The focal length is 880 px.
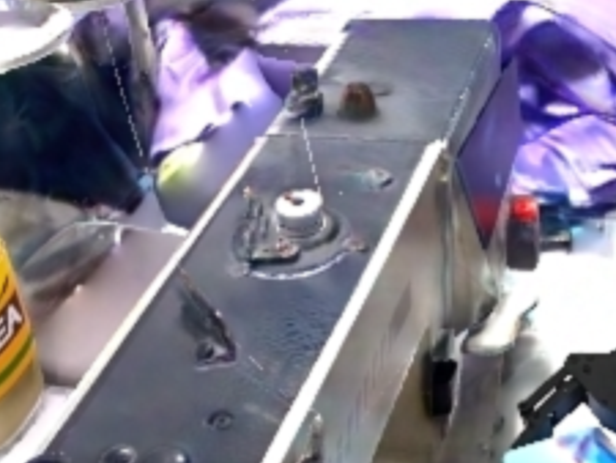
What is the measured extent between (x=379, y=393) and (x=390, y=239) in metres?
0.072

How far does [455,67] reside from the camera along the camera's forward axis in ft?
1.829

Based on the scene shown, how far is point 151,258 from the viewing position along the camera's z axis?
71.9cm

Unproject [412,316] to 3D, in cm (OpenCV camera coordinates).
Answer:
(5.4, 4.3, 45.3)

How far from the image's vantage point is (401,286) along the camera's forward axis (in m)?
0.426

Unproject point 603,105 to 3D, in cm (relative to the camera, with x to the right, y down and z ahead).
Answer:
(28.8, -12.3, 83.3)

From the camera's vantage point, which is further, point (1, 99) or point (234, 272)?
point (1, 99)

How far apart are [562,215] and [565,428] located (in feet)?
0.798

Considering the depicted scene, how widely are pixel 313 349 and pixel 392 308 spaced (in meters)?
0.079

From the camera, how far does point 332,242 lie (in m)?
0.402

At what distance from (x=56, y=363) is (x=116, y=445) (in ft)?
1.229

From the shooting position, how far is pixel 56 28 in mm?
638

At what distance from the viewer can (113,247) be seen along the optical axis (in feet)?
2.301

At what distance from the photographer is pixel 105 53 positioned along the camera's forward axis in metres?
0.899

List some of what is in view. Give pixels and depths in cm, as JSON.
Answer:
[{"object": "thread stand", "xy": [23, 34], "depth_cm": 63.2}]

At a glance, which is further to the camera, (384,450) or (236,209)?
(384,450)

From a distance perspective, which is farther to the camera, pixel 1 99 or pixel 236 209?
pixel 1 99

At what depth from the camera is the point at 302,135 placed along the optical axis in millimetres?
499
